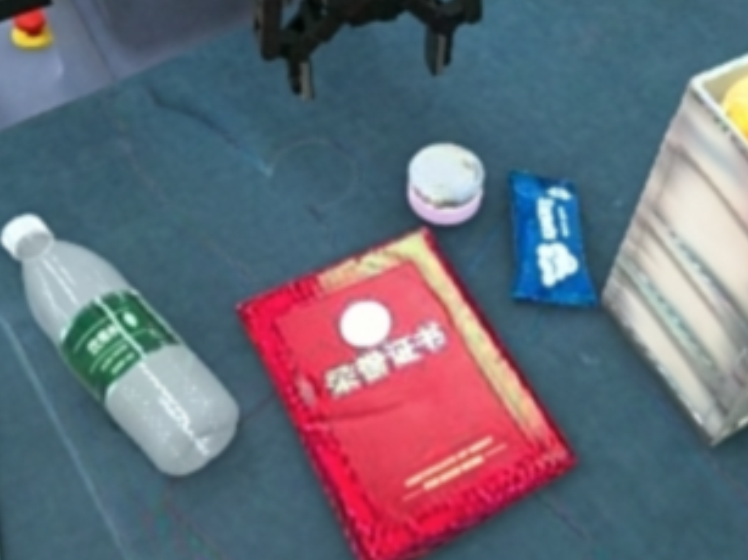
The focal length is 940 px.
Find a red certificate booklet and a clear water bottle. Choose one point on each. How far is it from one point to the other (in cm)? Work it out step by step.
Red certificate booklet: pixel (374, 402), depth ≈ 65.1 cm
Clear water bottle: pixel (193, 420), depth ≈ 57.7 cm
Offset across the image ≈ 10.4 cm
Depth offset = 65.1 - 57.7 = 7.4 cm
Distance = √(offset across the image² + depth offset²) = √(10.4² + 7.4²) = 12.8 cm
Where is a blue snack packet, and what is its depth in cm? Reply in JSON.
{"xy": [537, 227], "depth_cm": 74.1}
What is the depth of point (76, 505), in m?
0.601
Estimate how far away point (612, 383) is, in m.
0.682
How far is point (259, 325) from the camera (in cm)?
68.2
